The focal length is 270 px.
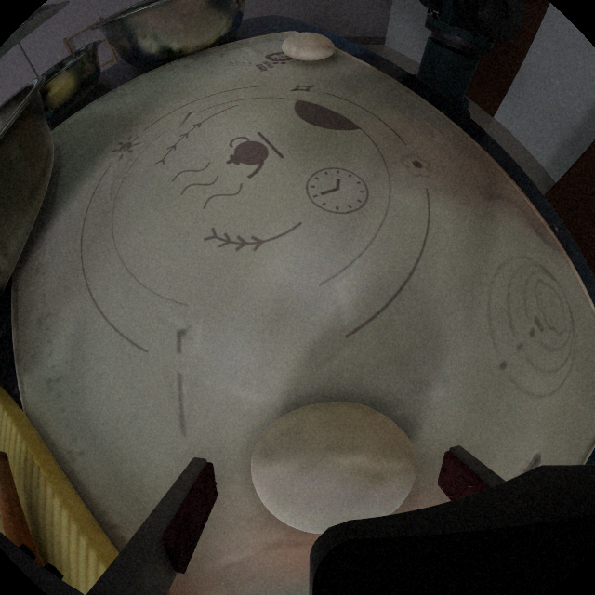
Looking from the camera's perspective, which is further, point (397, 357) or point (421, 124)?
point (421, 124)

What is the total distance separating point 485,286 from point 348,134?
148 mm

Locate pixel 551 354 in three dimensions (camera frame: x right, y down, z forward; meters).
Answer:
(0.172, 0.039, 0.120)

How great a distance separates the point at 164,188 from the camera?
163 mm

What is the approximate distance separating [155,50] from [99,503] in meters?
0.500

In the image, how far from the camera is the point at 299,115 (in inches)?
7.37

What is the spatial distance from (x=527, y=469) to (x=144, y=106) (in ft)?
1.512

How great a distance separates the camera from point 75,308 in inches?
5.27

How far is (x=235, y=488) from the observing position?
4.08 inches

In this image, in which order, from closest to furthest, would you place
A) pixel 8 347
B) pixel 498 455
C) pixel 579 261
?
pixel 498 455, pixel 8 347, pixel 579 261

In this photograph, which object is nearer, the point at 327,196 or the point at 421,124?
the point at 327,196

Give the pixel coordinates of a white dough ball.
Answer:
(317, 47)

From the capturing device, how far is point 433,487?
0.331 feet

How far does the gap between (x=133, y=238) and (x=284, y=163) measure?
4.46 inches

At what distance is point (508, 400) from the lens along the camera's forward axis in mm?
114

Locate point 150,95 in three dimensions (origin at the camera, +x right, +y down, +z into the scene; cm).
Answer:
(-17.5, -24.0, 21.9)

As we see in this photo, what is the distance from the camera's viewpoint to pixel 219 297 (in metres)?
0.135

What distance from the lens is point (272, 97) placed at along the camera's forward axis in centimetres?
19.9
